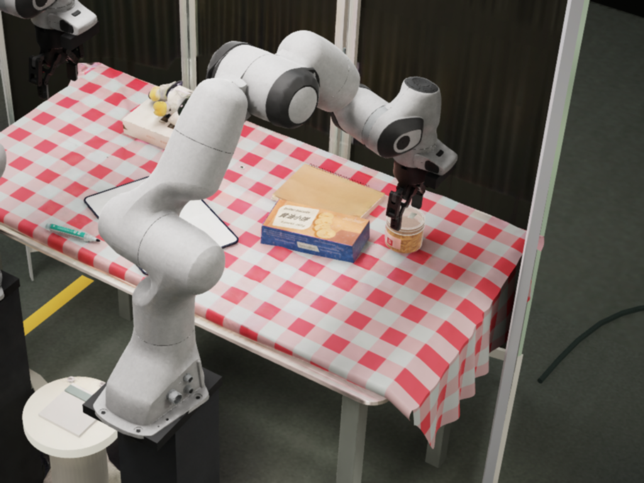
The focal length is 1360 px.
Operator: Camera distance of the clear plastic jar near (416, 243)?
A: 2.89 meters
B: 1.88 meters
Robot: A: 2.89 meters
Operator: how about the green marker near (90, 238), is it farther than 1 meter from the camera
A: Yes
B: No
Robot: A: Yes
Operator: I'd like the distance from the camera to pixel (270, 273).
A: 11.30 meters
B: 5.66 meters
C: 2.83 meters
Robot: C: 2.83 meters
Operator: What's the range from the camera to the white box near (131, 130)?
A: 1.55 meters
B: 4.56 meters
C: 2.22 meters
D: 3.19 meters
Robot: D: 3.19 meters
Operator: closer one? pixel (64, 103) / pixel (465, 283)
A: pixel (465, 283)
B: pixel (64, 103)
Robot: A: pixel (465, 283)
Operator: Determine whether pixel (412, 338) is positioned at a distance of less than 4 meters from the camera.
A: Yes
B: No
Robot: A: Yes
